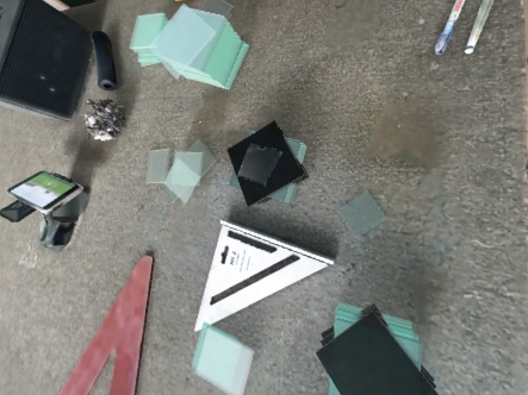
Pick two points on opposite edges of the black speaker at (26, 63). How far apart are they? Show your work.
Real size ≈ 24.1 cm
Endpoints: (12, 109), (46, 2)
Apparent size = √((46 − 12)² + (109 − 2)²) = 112 px
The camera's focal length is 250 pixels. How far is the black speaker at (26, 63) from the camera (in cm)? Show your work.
Distance from the camera = focal length × real size ÷ apparent size = 250 × 24.1 ÷ 112 = 53.8 cm
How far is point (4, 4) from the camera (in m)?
0.514
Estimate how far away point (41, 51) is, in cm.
53.1
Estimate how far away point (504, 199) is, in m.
0.309
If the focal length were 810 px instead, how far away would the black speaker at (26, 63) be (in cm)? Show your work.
Distance from the camera = focal length × real size ÷ apparent size = 810 × 24.1 ÷ 112 = 174.3 cm
